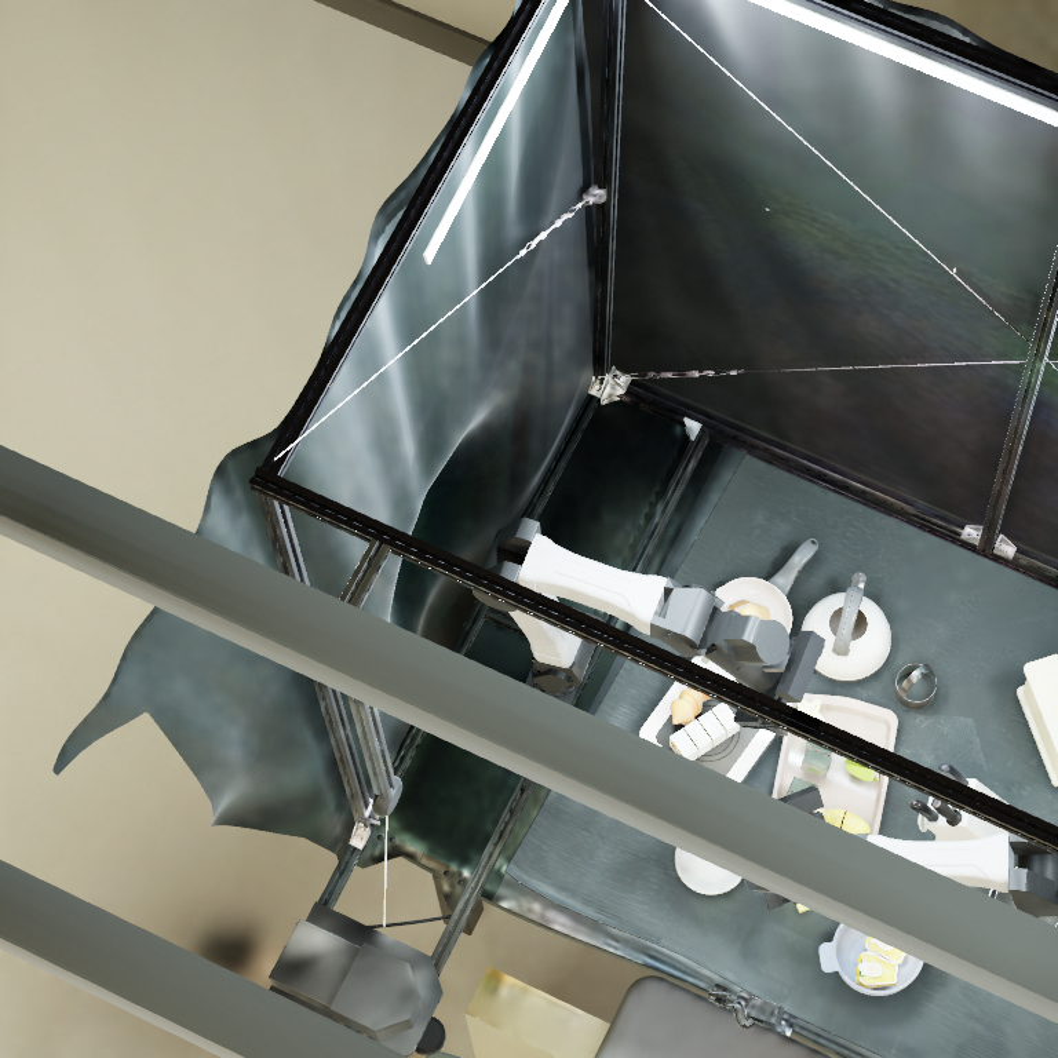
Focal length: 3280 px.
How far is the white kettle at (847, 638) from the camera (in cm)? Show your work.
Real span ≈ 12.5 cm
Endpoints: (827, 596), (866, 677)
Span in pixels = √((866 − 827)² + (677 − 596)²) = 90 px
Depth = focal length × real span ÷ span in pixels = 3280 × 12.5 ÷ 90 = 455.6 cm
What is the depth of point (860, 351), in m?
4.29
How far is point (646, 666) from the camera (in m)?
3.25
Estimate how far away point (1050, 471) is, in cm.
434.2
